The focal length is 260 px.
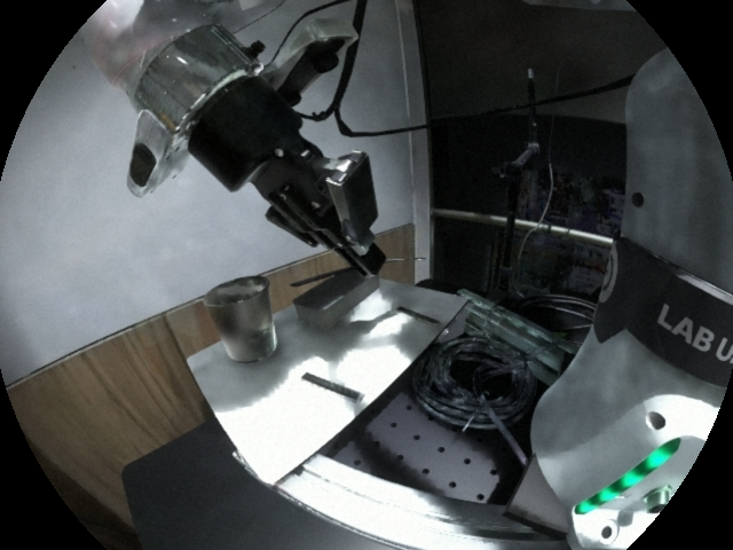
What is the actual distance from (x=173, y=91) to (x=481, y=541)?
0.306 m

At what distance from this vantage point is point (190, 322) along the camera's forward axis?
500mm

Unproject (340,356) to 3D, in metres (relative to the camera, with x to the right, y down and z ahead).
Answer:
(-0.025, 0.079, 0.241)

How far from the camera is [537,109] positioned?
2.164 feet

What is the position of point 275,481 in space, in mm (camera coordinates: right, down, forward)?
(-57, 130, 120)

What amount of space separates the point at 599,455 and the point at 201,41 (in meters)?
0.309

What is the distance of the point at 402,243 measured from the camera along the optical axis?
1.018 metres

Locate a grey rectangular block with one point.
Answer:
(341, 292)

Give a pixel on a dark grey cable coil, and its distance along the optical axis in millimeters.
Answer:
[487,421], 185 millimeters

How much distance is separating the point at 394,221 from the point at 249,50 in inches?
33.74

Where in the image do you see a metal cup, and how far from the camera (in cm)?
(252, 339), 22.6 cm

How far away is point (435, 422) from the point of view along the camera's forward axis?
209mm

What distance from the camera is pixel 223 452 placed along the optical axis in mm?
189

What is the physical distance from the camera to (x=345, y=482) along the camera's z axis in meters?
0.129

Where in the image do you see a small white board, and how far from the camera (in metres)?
(393, 329), 0.276 metres

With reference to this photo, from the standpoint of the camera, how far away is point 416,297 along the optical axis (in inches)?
13.40

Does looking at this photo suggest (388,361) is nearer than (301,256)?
Yes

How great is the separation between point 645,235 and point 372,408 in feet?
0.825

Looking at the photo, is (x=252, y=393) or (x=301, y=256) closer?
(x=252, y=393)

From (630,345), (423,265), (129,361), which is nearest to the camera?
(630,345)

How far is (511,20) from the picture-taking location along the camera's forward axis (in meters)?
0.535
